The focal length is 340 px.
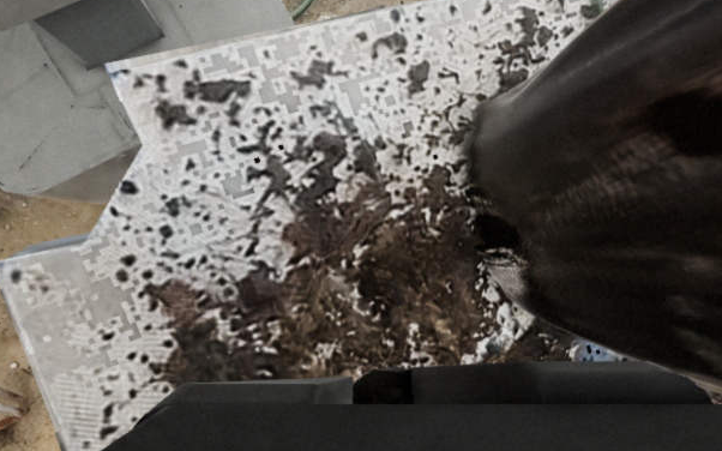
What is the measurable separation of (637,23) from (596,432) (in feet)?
0.466

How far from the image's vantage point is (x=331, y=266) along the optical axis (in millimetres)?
211

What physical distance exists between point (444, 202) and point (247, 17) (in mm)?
501

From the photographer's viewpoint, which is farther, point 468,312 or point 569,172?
point 468,312

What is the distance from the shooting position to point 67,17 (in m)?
0.403

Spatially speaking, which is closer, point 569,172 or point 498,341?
point 569,172

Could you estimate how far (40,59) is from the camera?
0.483 meters

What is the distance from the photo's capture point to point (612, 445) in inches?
1.23

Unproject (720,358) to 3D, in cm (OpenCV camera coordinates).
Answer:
(13.5, 5.0, 12.6)

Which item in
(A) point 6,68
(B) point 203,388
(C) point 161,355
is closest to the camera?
(B) point 203,388

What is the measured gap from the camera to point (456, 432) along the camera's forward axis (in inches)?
1.28

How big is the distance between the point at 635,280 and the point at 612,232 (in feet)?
0.075

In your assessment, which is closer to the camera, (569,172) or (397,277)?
(569,172)

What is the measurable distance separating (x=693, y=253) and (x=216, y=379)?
232 mm

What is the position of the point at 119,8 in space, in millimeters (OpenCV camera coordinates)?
(-307, -275, 430)

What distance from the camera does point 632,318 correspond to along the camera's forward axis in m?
0.151

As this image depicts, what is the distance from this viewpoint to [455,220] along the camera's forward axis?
22.8 cm

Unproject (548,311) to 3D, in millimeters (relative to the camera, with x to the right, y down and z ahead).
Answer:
(108, 49, 193)

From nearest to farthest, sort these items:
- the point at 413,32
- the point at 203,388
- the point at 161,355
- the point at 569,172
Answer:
the point at 203,388
the point at 569,172
the point at 161,355
the point at 413,32

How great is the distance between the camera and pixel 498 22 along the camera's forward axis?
0.239 m

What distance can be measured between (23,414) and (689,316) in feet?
3.336

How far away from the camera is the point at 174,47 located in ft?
1.705

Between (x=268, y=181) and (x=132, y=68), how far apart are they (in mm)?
99
